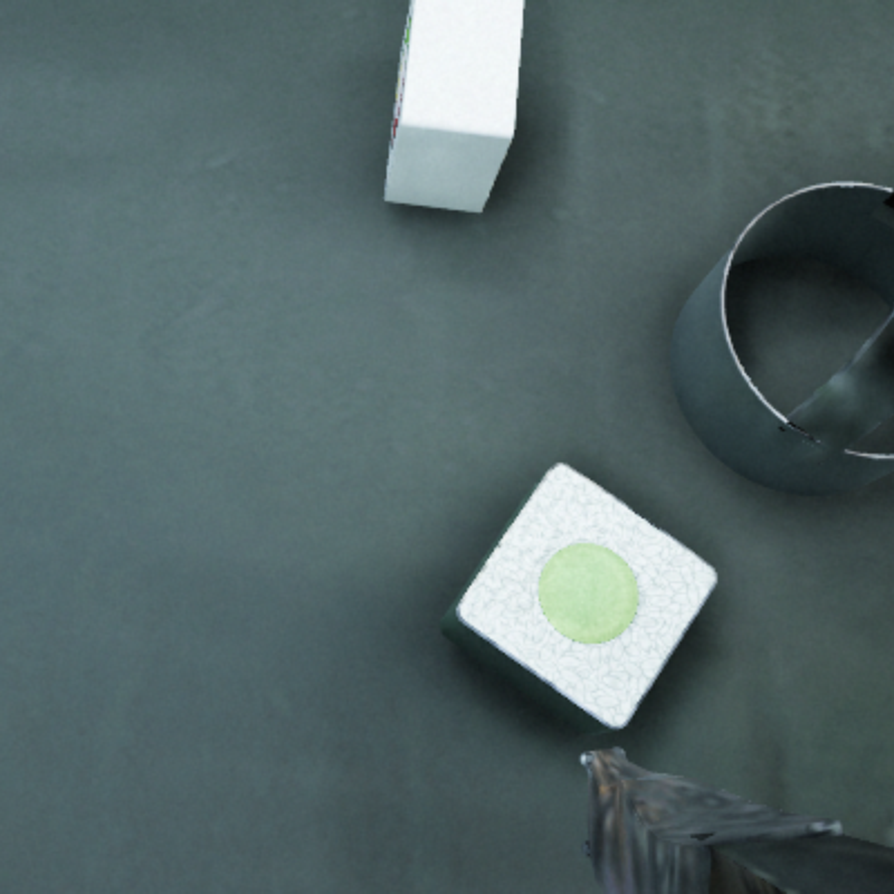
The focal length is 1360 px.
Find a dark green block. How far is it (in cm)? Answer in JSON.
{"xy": [609, 582], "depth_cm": 25.4}
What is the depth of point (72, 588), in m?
0.27
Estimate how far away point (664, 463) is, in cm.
28.3
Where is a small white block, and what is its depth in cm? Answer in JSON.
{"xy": [461, 101], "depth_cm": 26.1}
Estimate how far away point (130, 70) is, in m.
0.30
